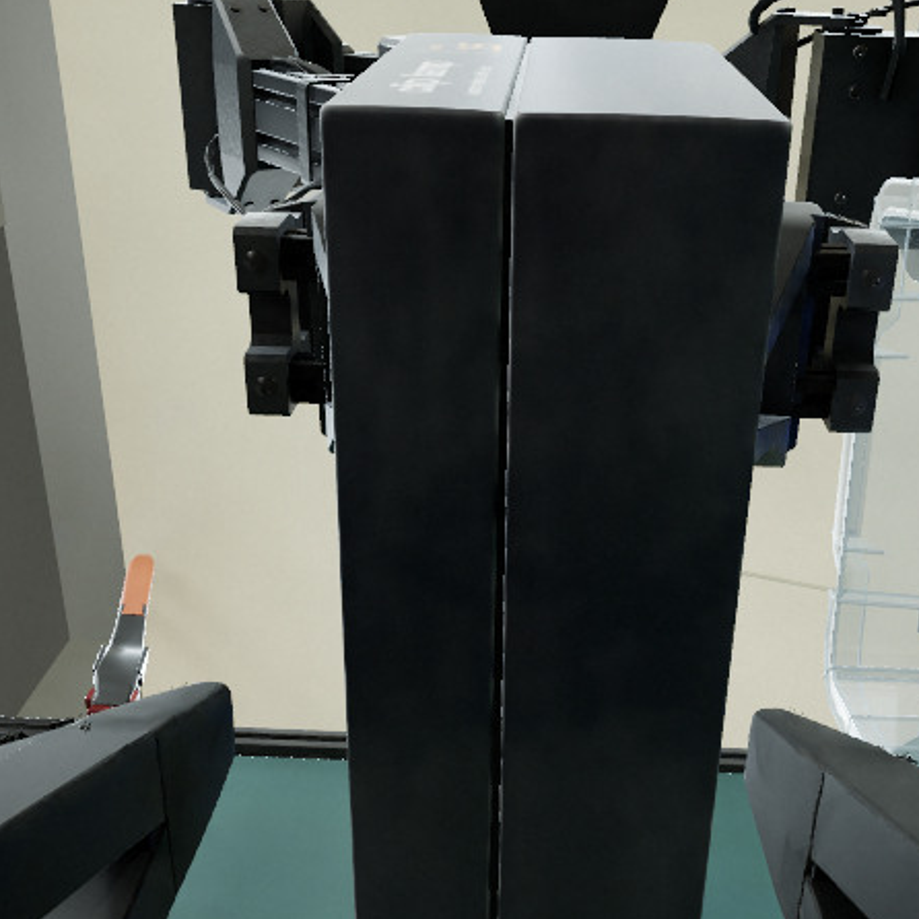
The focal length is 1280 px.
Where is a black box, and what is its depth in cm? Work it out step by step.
Location: (512, 458)
Edges: (338, 535), (743, 549)
Size in pixels = sqrt((743 - 338)^2 + (549 - 535)^2) = 405 px
True size: about 5.1 cm
Distance = focal length * true size / size in pixels = 1280 * 5.1 / 405 = 16.1 cm
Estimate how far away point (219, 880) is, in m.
0.738
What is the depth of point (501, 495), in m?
0.161
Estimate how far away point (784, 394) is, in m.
0.302
